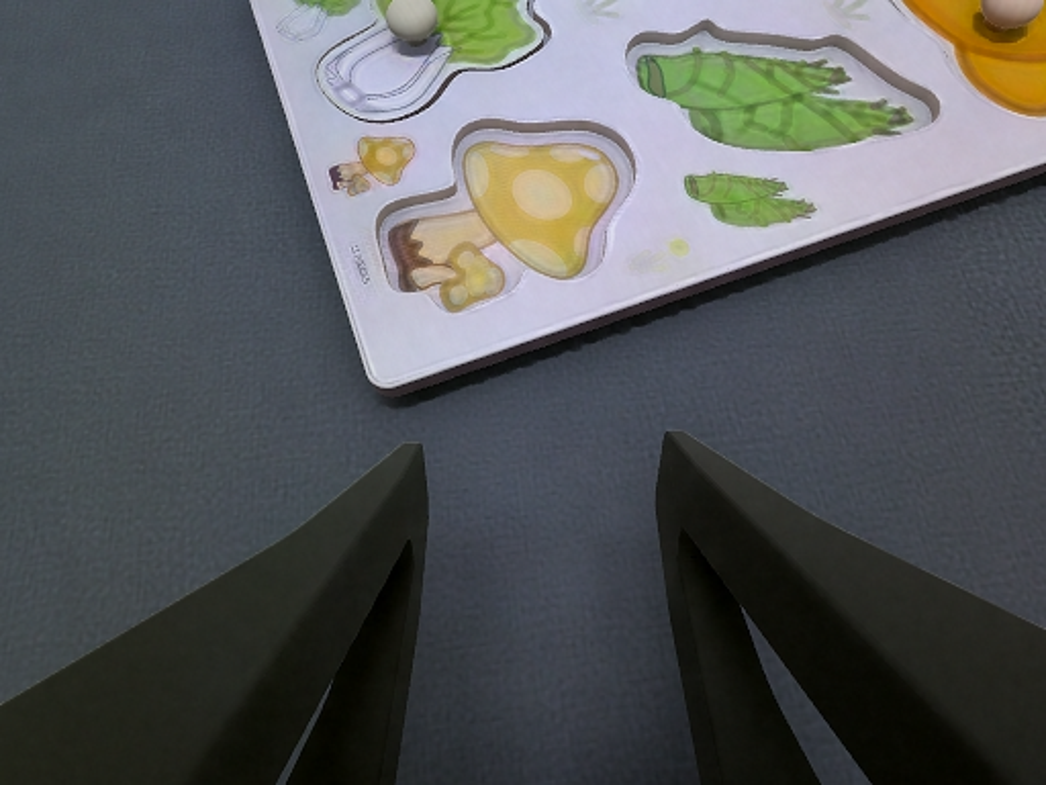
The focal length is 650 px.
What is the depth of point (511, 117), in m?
0.167
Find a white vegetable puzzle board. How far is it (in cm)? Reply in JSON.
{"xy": [756, 131], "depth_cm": 16.7}
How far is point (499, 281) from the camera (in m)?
0.151
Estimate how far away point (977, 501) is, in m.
0.136
